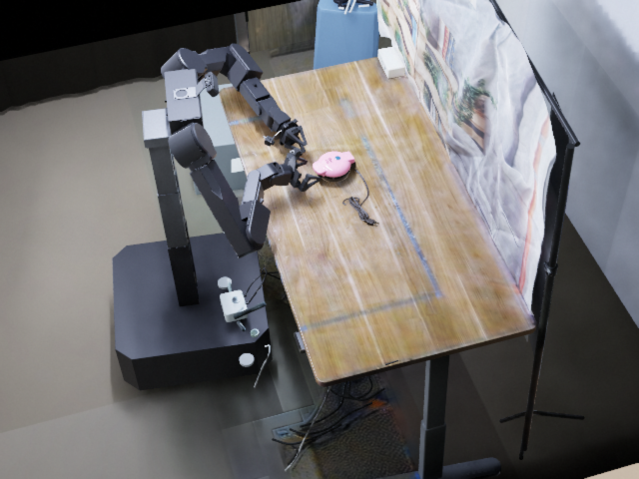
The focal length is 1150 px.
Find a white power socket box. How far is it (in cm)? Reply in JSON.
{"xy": [388, 54], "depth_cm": 460.5}
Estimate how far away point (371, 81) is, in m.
4.57
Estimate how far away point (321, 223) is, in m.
4.06
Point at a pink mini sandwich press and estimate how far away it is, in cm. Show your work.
Pixel: (335, 167)
Opposite edges: (324, 153), (346, 177)
Apparent span = √((346 − 324)² + (177 − 153)²) = 33 px
Real span ≈ 12.1 cm
Distance from the camera = focal length × real span ÷ apparent span = 1150 × 12.1 ÷ 33 = 421.7 cm
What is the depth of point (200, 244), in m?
4.84
